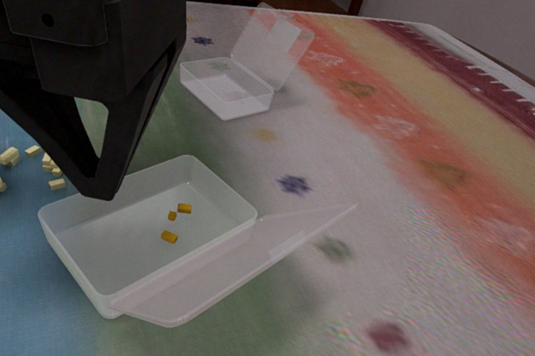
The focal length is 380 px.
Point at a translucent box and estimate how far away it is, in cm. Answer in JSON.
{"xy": [88, 246], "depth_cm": 19.8}
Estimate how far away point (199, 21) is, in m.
0.450
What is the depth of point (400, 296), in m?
0.211
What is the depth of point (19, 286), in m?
0.177
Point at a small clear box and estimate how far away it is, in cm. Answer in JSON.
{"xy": [251, 54], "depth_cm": 33.9}
